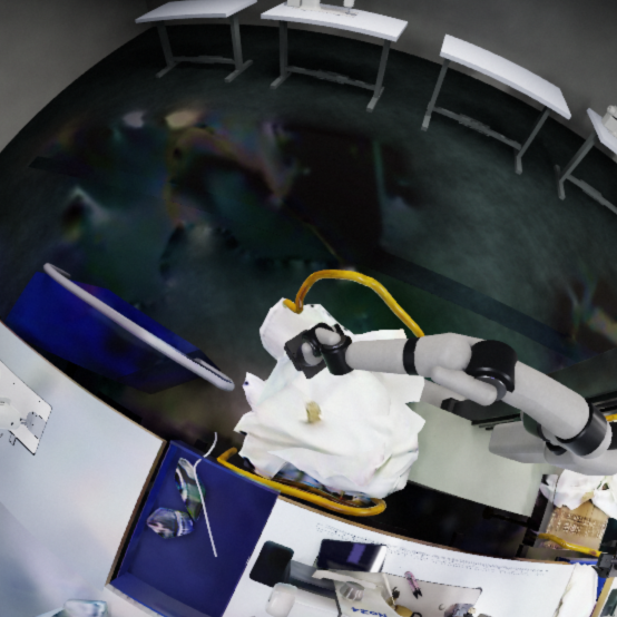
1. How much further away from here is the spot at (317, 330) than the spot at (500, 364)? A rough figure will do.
0.23 metres
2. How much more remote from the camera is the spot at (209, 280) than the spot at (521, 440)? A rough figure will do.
1.09 metres
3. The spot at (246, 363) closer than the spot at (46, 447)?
no
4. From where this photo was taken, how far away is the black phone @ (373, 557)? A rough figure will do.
0.65 metres
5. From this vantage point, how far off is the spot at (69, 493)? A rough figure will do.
0.66 metres
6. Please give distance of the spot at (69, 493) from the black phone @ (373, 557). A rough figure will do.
0.86 metres
